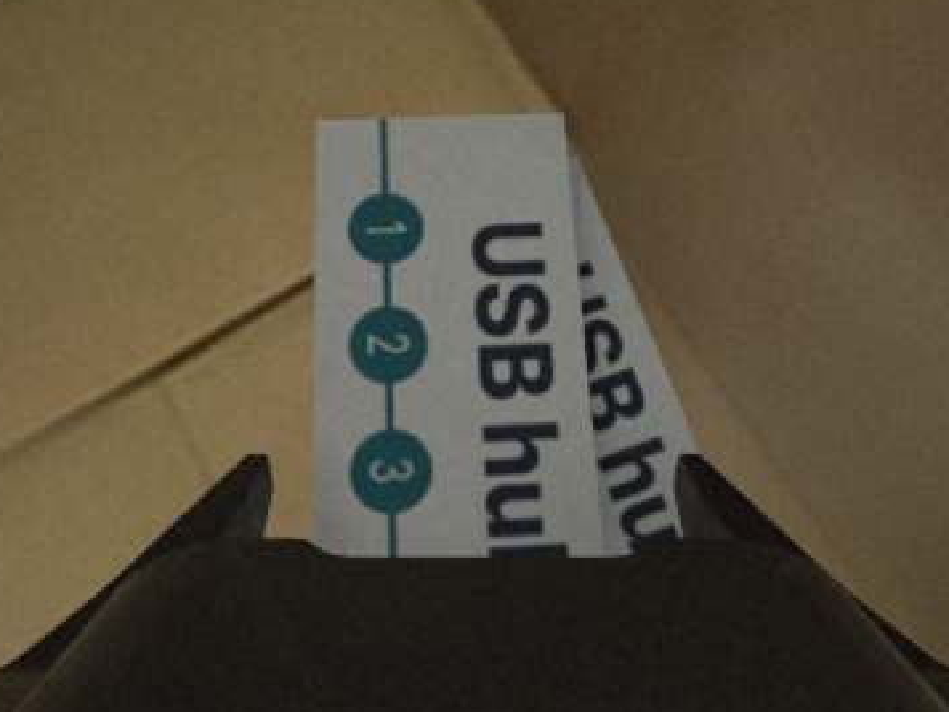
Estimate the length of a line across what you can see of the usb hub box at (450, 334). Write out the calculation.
Actual span ~ 6.8 cm
Endpoints: (314, 334), (584, 334)
Span in pixels = 584 - 314 = 270 px
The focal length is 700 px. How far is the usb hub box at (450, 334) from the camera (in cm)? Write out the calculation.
Depth = focal length * actual span / span in pixels = 700 * 6.8 / 270 = 17.6 cm
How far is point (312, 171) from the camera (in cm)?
24.6
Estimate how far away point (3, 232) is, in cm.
23.6
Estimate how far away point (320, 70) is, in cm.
25.6
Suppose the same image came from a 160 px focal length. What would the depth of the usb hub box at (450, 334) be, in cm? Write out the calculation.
Depth = focal length * actual span / span in pixels = 160 * 6.8 / 270 = 4.0 cm
